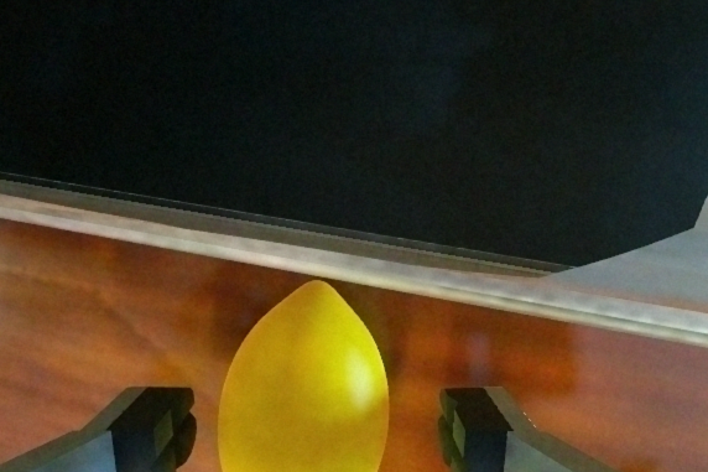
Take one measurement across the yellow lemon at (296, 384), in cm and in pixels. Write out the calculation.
Actual size ≈ 3.6 cm
Edges: (224, 384), (387, 384)
Apparent size = 387 - 224 = 163 px
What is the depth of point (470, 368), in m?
0.098
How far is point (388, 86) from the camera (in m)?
0.055
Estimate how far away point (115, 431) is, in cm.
6.6
